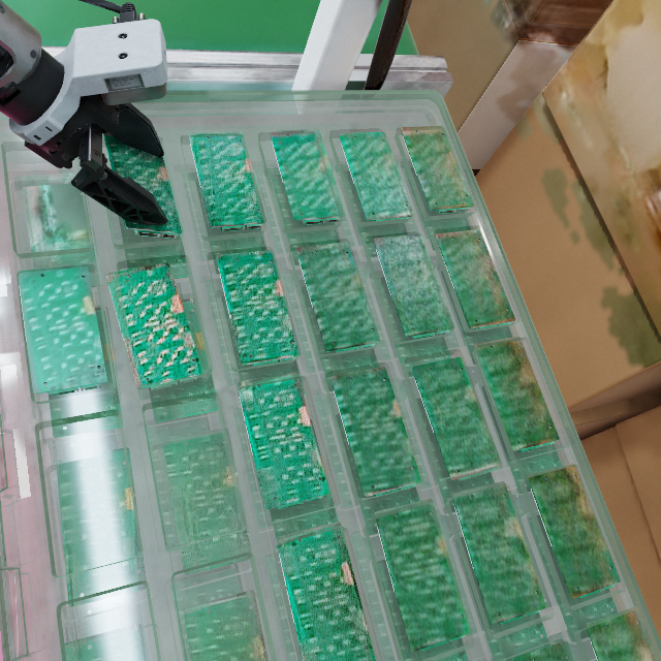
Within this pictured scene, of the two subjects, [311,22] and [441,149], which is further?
[311,22]

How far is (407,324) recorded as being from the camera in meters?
0.538

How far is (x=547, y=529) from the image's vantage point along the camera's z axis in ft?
1.642

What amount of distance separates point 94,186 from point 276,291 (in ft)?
0.505

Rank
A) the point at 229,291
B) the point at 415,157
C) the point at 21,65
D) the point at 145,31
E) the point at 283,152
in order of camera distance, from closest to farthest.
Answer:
the point at 21,65 < the point at 145,31 < the point at 229,291 < the point at 283,152 < the point at 415,157

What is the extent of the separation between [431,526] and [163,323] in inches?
9.70

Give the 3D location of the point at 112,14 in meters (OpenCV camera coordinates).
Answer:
(-0.228, -0.329, 0.677)

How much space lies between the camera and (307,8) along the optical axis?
0.762 m

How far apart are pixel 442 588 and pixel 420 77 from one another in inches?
22.33

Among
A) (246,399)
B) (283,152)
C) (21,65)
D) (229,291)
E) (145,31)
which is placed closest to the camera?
(21,65)

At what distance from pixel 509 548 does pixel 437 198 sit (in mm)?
310

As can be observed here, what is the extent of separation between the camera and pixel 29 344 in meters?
0.446

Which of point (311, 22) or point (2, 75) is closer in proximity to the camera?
point (2, 75)

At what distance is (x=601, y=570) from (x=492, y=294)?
0.238 metres

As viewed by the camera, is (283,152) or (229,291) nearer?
(229,291)

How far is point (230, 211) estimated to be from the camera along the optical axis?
534 millimetres

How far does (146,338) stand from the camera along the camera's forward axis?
471 mm

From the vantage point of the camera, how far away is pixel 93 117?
0.430 metres

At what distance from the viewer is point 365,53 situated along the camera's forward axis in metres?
0.759

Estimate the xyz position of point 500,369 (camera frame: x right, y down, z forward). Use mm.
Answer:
(143, 33, 547)

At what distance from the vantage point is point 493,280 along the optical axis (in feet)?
1.911

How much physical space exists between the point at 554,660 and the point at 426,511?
135 millimetres

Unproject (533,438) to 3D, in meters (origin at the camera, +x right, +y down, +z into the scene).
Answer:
(0.165, 0.088, 0.529)
